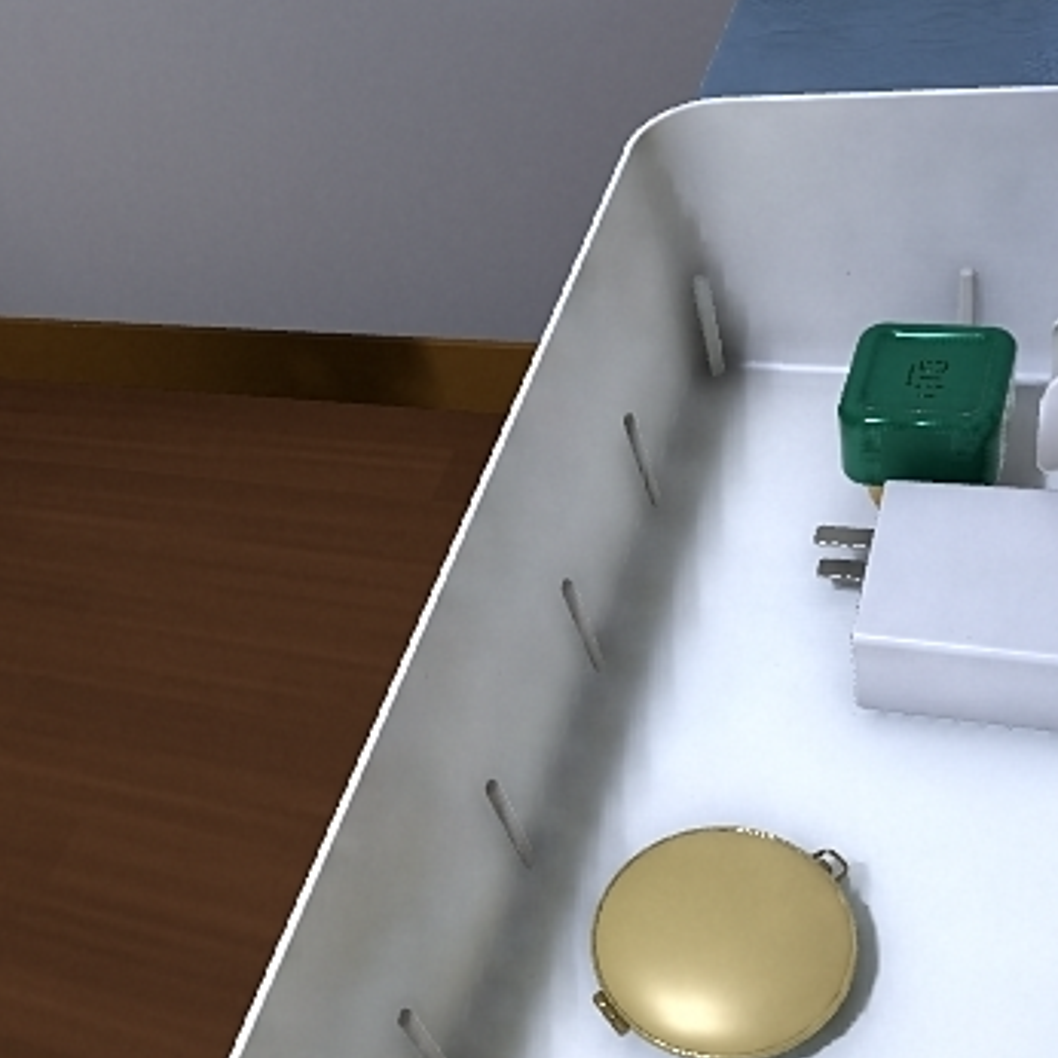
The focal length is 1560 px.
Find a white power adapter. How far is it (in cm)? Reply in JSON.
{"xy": [1032, 619], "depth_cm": 35.3}
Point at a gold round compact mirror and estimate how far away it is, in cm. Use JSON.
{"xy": [695, 940], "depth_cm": 33.6}
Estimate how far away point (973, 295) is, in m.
0.426
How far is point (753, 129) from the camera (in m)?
0.418
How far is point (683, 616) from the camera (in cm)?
41.9
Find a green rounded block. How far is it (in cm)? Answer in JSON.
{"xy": [924, 417], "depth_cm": 38.6}
